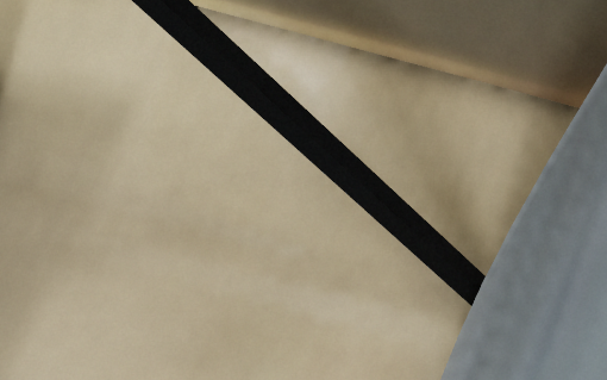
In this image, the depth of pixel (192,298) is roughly 44 centimetres.
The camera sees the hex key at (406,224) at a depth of 40 centimetres.
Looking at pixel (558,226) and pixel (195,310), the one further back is pixel (195,310).
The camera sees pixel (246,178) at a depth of 45 centimetres.
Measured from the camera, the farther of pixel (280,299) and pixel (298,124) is pixel (280,299).
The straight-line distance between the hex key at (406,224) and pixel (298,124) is 4 centimetres.
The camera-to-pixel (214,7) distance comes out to 47 centimetres.
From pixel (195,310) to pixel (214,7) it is 9 centimetres.
